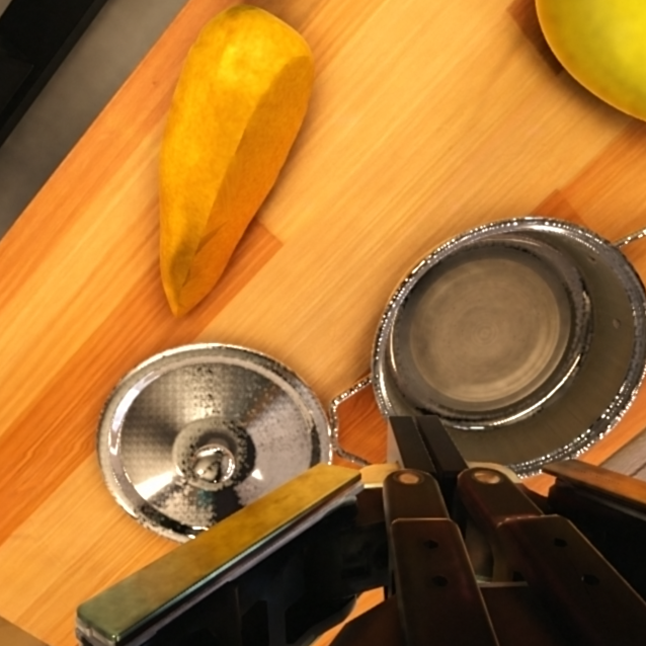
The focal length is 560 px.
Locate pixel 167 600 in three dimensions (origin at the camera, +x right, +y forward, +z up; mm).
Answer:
(-22, 78, -40)

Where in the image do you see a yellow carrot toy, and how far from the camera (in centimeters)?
[241, 83], 15.6 centimeters

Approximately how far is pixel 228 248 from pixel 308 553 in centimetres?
11.9

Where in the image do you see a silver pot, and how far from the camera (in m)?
(532,383), 0.233 m

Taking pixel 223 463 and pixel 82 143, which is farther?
pixel 223 463

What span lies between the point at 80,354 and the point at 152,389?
0.031 m

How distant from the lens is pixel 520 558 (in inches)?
3.56

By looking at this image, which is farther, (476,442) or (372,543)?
(476,442)

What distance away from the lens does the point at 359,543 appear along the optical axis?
0.111 meters

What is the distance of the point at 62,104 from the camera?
2.342 ft

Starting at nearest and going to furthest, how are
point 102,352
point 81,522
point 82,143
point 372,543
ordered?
point 372,543
point 82,143
point 102,352
point 81,522

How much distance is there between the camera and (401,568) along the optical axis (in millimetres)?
85

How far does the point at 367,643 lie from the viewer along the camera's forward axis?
0.078 m

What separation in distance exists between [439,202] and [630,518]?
134 mm

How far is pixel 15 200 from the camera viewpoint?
2.444ft

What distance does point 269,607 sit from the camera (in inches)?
3.77

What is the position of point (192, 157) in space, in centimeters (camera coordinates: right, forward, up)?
(-3.9, 16.7, 4.9)

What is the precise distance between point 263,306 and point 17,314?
0.311 feet

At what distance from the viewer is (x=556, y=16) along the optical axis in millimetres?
169
